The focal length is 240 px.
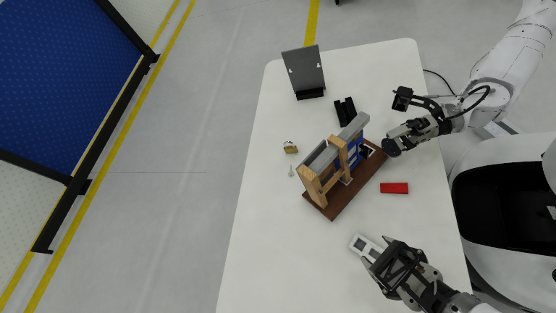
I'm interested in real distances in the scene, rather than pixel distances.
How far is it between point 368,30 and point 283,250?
6.137 feet

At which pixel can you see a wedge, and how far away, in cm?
(402, 186), 64.5 cm

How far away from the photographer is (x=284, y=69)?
102.5 cm

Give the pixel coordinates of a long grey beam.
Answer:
(359, 119)

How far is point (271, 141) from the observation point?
2.827 feet

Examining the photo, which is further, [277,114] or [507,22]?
[507,22]

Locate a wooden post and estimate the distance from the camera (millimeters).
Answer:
(338, 143), 528 millimeters

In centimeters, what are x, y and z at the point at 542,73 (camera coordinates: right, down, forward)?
(144.0, -45.1, 131.8)

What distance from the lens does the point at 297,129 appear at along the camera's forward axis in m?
0.85

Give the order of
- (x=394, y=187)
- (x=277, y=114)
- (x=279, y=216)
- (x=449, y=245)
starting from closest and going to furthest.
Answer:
(x=449, y=245), (x=394, y=187), (x=279, y=216), (x=277, y=114)

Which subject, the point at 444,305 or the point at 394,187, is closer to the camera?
the point at 444,305

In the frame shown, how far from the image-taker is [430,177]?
648 mm

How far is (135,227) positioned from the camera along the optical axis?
1.62m

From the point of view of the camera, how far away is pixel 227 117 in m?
1.87

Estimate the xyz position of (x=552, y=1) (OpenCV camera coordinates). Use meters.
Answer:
(0.608, -0.344, 0.536)

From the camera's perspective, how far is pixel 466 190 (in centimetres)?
95.5

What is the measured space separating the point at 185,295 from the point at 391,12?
2410mm

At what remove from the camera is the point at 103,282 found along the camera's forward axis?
149.3 centimetres

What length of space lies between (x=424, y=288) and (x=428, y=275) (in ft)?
0.09

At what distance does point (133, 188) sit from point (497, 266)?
2.05 metres

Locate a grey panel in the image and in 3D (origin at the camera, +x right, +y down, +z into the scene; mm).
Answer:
[296,61], at (61, -313, 795)
